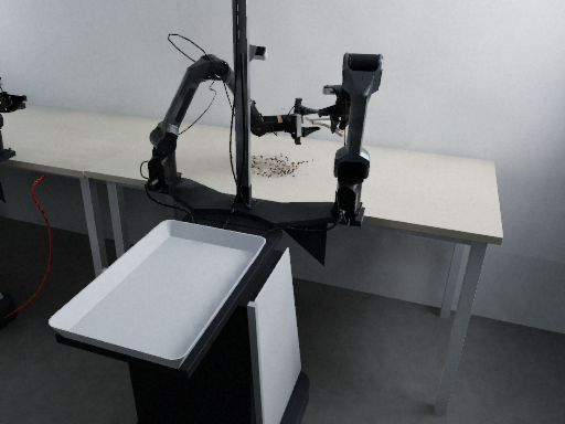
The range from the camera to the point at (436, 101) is 1.93 meters.
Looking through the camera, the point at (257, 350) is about 1.14 meters away.
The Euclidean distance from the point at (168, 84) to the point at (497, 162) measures 1.50 meters.
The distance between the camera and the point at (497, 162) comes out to 1.95 meters.
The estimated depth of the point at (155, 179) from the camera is 1.53 meters.
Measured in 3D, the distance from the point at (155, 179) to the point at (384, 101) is 1.01 meters.
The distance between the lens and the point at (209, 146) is 2.03 meters.
